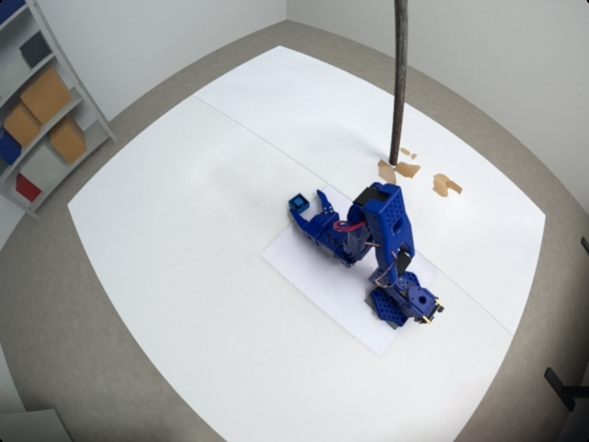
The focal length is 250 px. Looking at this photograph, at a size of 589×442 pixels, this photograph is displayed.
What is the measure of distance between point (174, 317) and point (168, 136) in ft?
1.582

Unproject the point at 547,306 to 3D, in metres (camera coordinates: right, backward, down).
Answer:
(1.728, -1.028, 0.585)

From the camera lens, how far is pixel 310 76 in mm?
723

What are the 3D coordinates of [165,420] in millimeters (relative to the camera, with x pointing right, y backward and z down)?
(-652, -870, 1007)

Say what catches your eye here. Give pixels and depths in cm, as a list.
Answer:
- blue block (298, 199): 50.0 cm

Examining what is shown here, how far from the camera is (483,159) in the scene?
58.4cm

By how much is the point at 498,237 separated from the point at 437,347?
12.61 inches

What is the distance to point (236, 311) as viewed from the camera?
0.434m

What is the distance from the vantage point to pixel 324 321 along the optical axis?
425 millimetres

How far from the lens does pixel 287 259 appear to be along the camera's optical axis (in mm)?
472

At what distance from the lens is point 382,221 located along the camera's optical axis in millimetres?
262

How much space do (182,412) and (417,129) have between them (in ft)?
4.985

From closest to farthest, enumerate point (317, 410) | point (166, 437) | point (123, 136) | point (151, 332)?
point (317, 410), point (151, 332), point (166, 437), point (123, 136)

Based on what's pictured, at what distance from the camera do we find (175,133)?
2.055 ft

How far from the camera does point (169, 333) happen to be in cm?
41.3

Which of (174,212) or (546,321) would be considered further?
(546,321)

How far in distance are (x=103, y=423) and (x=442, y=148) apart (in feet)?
6.706

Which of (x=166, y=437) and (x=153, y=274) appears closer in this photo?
(x=153, y=274)
